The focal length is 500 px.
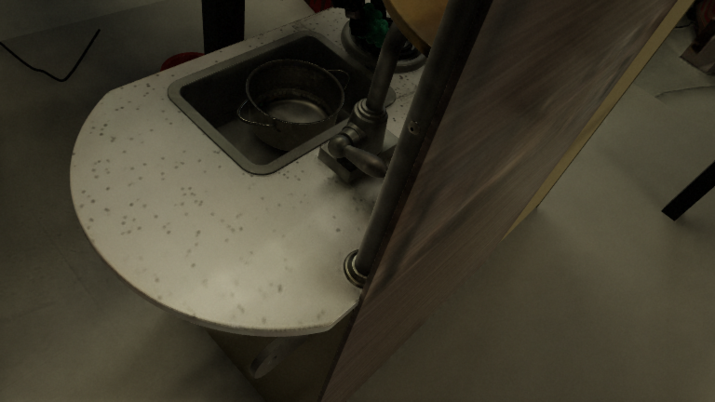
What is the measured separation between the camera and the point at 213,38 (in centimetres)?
107.7

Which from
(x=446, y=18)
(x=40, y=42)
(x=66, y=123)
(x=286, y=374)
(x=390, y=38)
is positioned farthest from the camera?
(x=40, y=42)

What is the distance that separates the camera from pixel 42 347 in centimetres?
93.4

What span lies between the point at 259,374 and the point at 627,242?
3.895 ft

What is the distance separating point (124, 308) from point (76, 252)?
174 mm

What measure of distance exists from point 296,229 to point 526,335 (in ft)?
2.693

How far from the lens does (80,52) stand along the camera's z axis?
56.89 inches

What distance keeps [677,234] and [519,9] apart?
4.779 feet

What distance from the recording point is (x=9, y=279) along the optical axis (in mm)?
1001

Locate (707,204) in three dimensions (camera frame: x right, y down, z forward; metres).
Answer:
(1.086, 0.010, 1.559)

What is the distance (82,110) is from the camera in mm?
1311

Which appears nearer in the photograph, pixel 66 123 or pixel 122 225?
pixel 122 225

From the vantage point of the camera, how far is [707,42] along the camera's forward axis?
2032 millimetres

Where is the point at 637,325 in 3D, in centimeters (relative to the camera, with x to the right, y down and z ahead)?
(68.2, 30.3, 122.3)

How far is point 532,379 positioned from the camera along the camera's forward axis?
108.3 cm

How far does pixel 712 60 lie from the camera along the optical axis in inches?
80.39

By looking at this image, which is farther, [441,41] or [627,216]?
[627,216]
